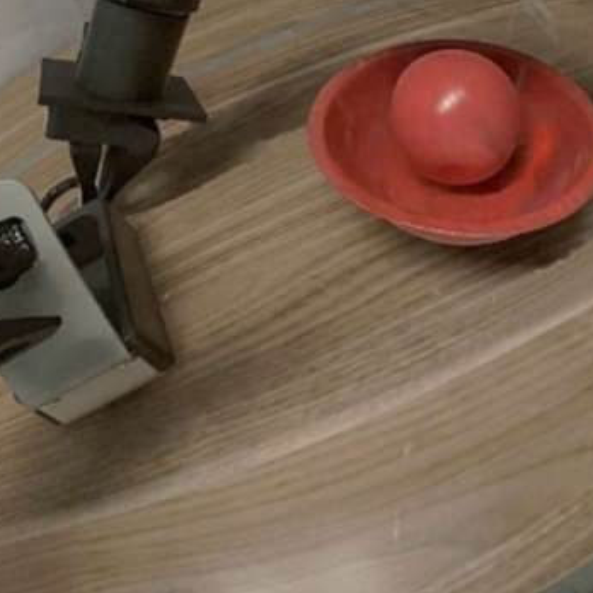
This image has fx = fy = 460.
Question: Q: distance between the point at (92, 280) and the point at (302, 551) in metres?
Answer: about 0.215 m

Question: Could you estimate how far the point at (431, 5) is from the camera in metres?
Answer: about 0.389 m

Question: distance camera the point at (445, 558)
In metres, please.
Answer: about 0.169 m

Question: Which has the larger depth value, the point at (92, 280) or the point at (234, 375)?
Answer: the point at (92, 280)

